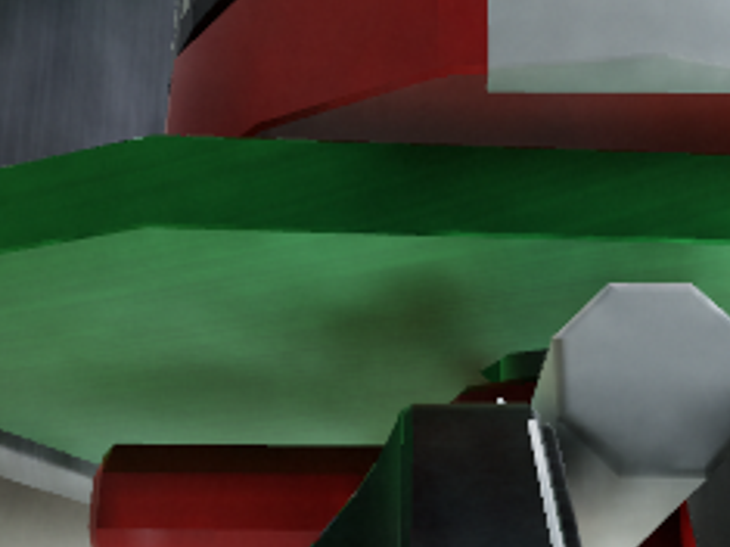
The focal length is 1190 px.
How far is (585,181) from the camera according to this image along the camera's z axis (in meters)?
0.093

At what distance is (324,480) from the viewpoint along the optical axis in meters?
0.112

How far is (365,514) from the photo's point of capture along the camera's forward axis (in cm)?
6.7

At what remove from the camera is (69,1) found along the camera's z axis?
174 millimetres

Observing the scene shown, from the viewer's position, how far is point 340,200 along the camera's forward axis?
9.2 cm

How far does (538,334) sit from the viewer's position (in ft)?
0.364

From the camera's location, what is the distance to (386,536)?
0.206 feet

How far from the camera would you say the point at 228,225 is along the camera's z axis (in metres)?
0.091
